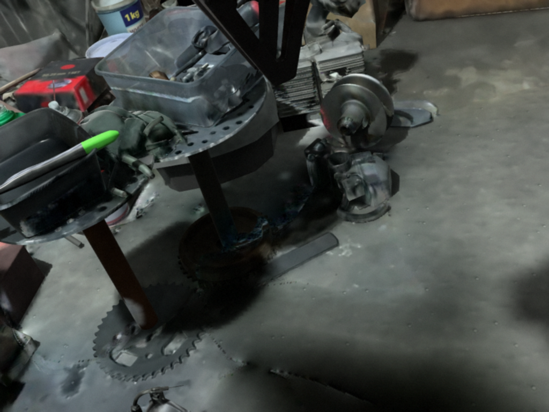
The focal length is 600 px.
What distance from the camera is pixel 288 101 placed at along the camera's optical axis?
40.64 inches

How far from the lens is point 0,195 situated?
0.623m

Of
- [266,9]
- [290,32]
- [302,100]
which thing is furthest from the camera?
[302,100]

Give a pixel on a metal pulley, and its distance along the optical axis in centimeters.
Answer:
(366, 101), 93.6 centimeters

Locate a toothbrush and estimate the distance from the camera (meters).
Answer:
[27, 175], 0.560 meters

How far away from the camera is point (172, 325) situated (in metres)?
0.791

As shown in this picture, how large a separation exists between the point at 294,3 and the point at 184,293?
580 millimetres

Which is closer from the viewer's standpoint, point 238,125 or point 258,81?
point 238,125

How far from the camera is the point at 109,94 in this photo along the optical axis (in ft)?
4.040

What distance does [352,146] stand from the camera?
3.292ft

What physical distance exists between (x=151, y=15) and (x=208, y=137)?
3.368 ft

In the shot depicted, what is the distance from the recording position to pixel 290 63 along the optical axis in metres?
0.341

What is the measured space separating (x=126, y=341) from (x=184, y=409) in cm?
18.3

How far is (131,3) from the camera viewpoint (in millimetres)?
1417

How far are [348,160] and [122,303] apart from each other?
14.99 inches

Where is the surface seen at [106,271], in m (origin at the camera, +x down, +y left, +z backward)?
(0.079, 0.203, -0.727)

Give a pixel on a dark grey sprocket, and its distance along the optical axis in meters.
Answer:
(147, 316), 0.782 meters

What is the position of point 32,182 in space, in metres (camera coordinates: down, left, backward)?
(-0.025, 0.254, -0.629)

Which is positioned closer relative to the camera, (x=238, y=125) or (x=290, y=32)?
(x=290, y=32)

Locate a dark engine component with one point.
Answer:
[320,177]

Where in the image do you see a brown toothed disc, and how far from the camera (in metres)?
(240, 229), 0.896 metres

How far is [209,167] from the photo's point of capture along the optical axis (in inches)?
31.03
